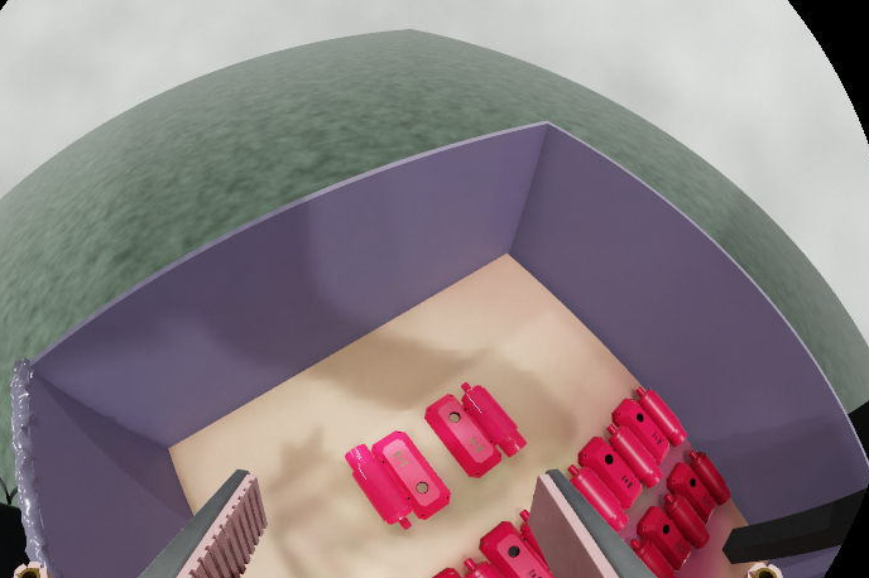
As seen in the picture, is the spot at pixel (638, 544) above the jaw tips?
No.
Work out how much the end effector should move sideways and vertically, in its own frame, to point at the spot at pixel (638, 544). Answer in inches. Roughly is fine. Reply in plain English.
Aligning the claw with the spot at pixel (638, 544) in gripper coordinates takes 10 inches right and 8 inches down.
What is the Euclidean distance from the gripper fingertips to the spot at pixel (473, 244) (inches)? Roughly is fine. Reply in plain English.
Straight-line range from the fingertips to the spot at pixel (473, 244): 14 inches.
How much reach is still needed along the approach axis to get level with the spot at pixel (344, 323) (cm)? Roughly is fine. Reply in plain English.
Along the tool axis, the spot at pixel (344, 323) sits beyond the tool tip by 27 centimetres.
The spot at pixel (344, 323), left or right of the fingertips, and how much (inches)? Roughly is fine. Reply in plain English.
The sideways correction needed to align the end effector with the spot at pixel (344, 323) is 2 inches left.
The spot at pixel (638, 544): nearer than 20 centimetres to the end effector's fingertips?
No.
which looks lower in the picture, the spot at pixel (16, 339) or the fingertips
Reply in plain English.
The fingertips are lower in the picture.
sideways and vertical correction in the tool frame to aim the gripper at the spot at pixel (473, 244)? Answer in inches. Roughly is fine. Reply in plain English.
To center the spot at pixel (473, 244) on the tool axis, the gripper moves 4 inches right and 4 inches up.
